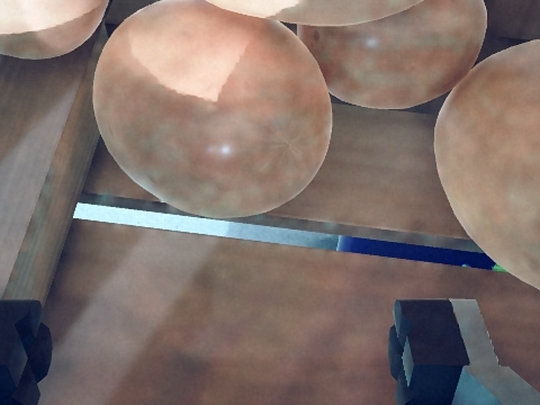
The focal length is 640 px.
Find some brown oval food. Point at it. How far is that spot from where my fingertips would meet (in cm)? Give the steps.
Where the fingertips would meet: pixel (219, 315), depth ≈ 12.8 cm
Brown oval food: pixel (173, 86), depth ≈ 13.7 cm
Ahead = object depth - fingertip depth = 13.7 - 12.8 = 0.9 cm
Right of the fingertips ≈ -1.0 cm
Down from the fingertips ≈ -4.7 cm
Straight-line distance = √(ahead² + right² + down²) = √(0.9² + (-1.0)² + (-4.7)²) = 4.9 cm
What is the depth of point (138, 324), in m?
0.17
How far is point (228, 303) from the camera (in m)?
0.18
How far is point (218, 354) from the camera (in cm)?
17.0
